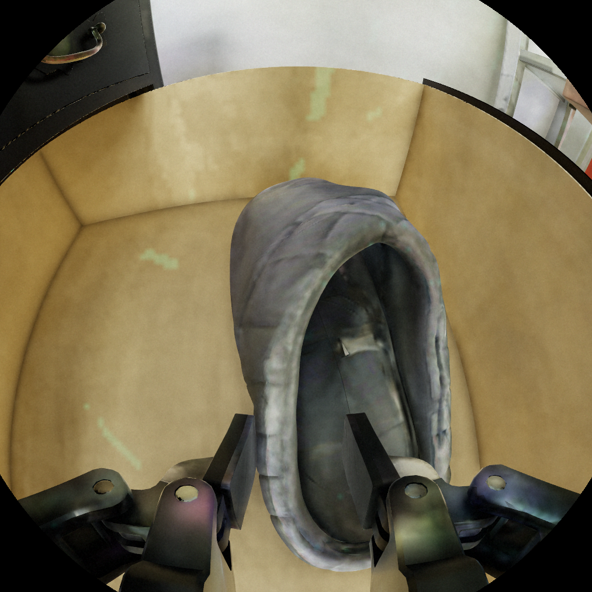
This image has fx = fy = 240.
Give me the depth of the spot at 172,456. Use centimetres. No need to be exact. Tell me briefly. Estimated at 11 cm.
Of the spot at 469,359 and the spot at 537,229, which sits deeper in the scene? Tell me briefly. The spot at 469,359 is the farther one.
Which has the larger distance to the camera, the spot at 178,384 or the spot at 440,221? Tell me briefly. My answer is the spot at 440,221.
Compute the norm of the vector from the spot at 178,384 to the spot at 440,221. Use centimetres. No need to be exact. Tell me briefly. Roughly 22 cm.
